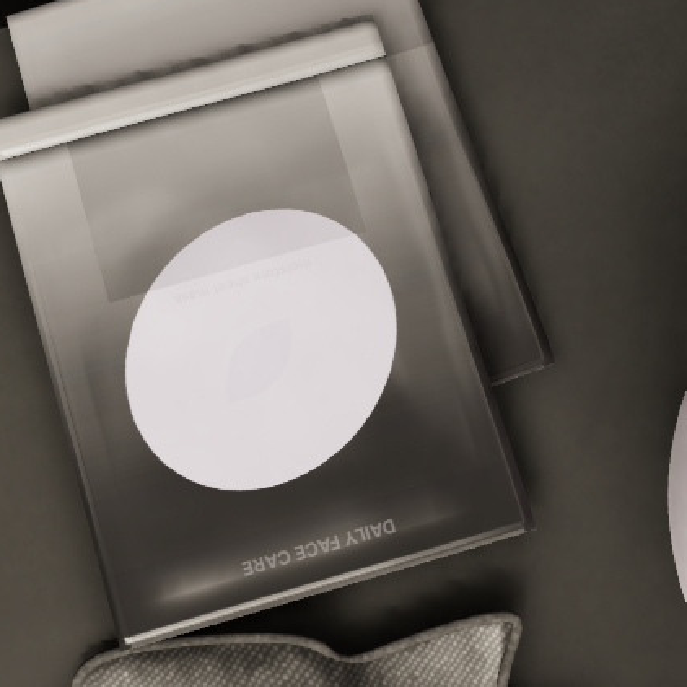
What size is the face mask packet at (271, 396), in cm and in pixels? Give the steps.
Real size: about 15.3 cm
Edges: (187, 109), (329, 590)
Apparent size = sqrt((329 - 187)^2 + (590 - 109)^2) = 502 px
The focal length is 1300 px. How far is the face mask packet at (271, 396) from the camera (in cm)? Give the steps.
Depth = focal length * real size / apparent size = 1300 * 15.3 / 502 = 39.6 cm
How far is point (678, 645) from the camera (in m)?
0.39
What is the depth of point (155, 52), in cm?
41.7
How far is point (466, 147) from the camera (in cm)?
41.3
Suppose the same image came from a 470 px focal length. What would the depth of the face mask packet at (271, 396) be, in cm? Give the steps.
Depth = focal length * real size / apparent size = 470 * 15.3 / 502 = 14.3 cm
